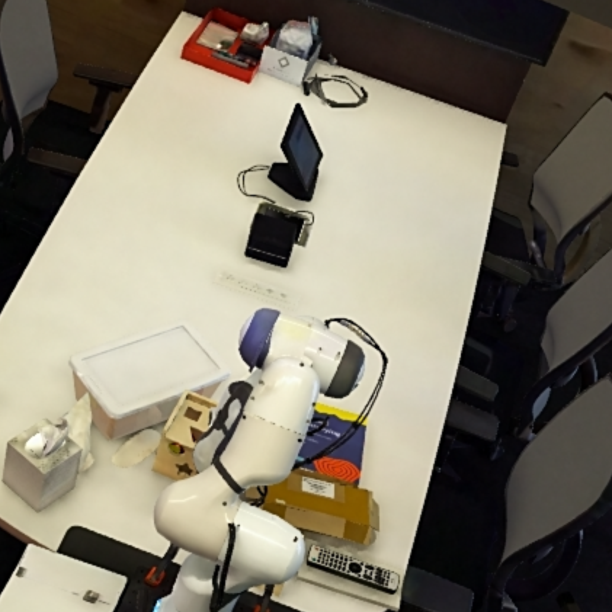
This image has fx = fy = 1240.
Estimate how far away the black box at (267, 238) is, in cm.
338.9
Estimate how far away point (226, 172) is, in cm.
368.0
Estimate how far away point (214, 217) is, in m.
3.509
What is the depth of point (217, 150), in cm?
375.0
